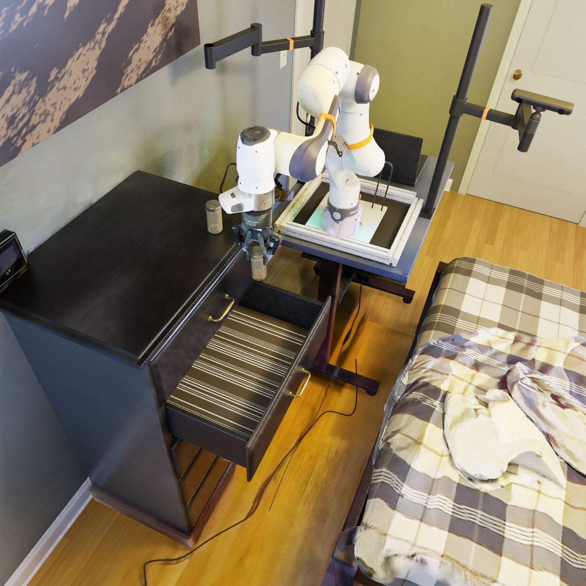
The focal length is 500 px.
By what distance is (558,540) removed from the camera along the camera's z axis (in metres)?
1.447

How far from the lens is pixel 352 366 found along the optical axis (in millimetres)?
2635

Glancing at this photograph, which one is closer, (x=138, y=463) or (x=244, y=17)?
(x=138, y=463)

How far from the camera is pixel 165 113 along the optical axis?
174.0 cm

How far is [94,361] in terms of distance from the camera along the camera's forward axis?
127.1 cm

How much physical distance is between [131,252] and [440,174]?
123.6 centimetres

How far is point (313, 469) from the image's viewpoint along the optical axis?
2223mm

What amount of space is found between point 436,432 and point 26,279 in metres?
1.325

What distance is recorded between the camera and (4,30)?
1.065 m

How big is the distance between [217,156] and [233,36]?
61.1cm

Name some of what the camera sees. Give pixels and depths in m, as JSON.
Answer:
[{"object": "crumpled cloth", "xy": [529, 390], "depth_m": 1.756}]

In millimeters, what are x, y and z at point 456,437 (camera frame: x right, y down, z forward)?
(526, 464, 1617)

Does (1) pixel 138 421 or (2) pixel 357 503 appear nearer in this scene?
(1) pixel 138 421

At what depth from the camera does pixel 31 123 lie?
1.202 metres

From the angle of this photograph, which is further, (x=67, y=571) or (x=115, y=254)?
(x=67, y=571)

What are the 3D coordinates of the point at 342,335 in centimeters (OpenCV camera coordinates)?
(27.5, 23.4, 278.4)

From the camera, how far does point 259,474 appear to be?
2193mm

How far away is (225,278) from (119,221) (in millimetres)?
367
